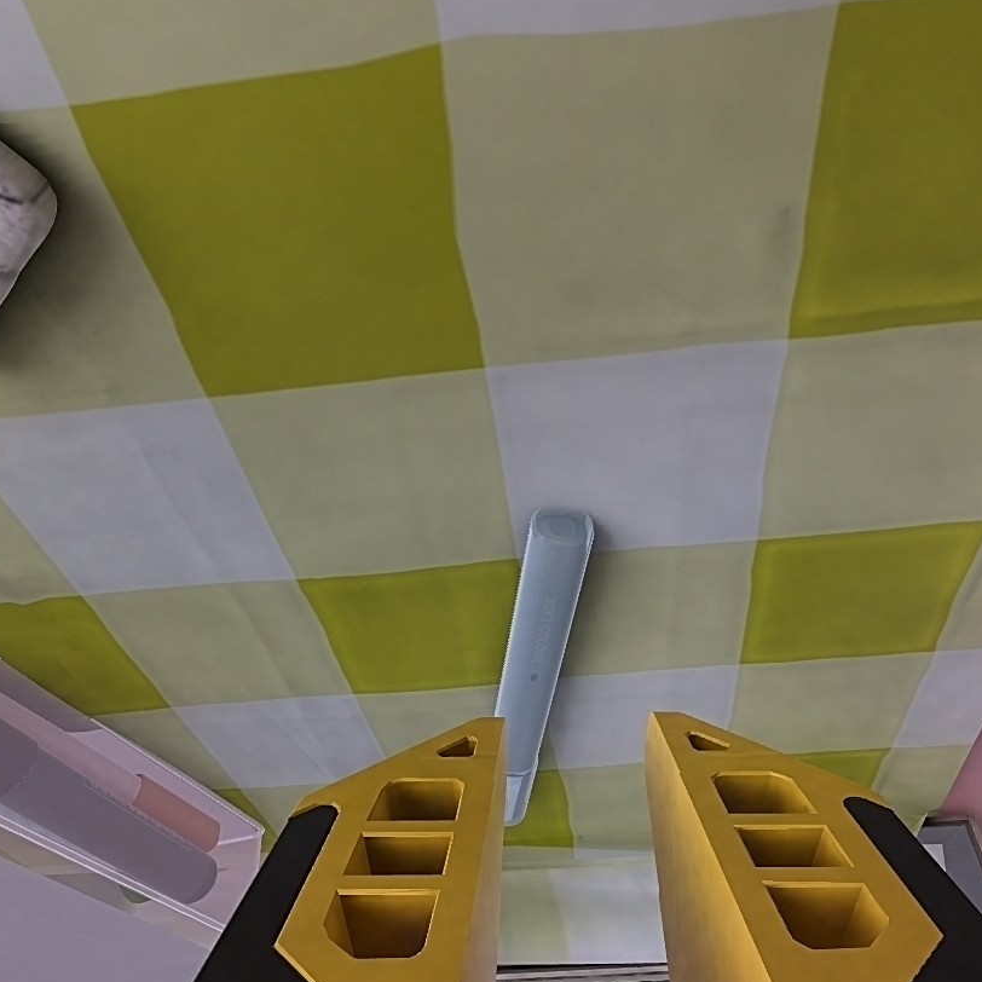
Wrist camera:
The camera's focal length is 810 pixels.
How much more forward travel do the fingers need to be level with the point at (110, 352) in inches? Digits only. 2.0
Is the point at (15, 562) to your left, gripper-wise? Yes
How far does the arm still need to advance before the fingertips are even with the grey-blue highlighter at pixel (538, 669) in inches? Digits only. 2.4
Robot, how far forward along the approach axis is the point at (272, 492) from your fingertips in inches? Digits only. 2.3
